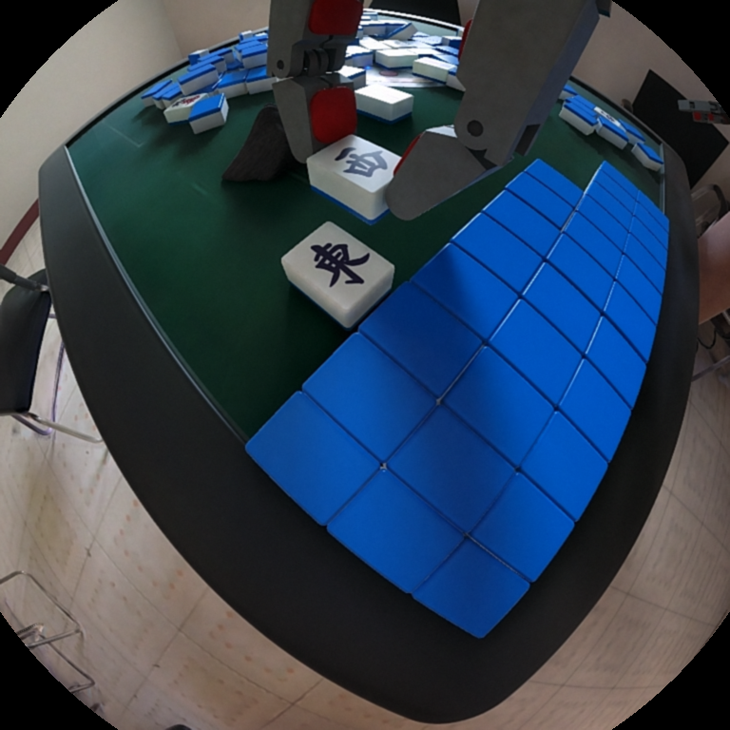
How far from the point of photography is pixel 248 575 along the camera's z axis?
0.108 metres

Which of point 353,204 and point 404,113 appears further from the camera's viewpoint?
point 404,113

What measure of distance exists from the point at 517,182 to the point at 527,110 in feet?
0.403

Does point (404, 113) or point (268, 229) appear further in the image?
point (404, 113)

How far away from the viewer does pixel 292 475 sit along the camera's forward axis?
0.359 feet

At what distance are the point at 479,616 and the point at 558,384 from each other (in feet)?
0.362

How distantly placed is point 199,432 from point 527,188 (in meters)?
0.238

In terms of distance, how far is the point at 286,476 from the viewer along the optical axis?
0.109m

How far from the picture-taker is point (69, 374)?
36.29 inches

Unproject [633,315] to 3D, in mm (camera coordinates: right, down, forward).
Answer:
(165, -31, 133)

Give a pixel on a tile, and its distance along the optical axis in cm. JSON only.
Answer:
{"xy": [650, 300], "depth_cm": 13.7}

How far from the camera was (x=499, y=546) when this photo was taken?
10.1 centimetres

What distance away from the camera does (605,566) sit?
0.346 feet

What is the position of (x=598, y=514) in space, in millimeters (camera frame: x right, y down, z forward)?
(123, 79, 113)

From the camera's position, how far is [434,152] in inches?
3.58

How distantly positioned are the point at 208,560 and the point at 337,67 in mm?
259

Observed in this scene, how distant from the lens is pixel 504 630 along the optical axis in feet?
0.319

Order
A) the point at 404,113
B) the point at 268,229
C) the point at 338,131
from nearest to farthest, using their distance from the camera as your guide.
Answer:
the point at 338,131, the point at 268,229, the point at 404,113
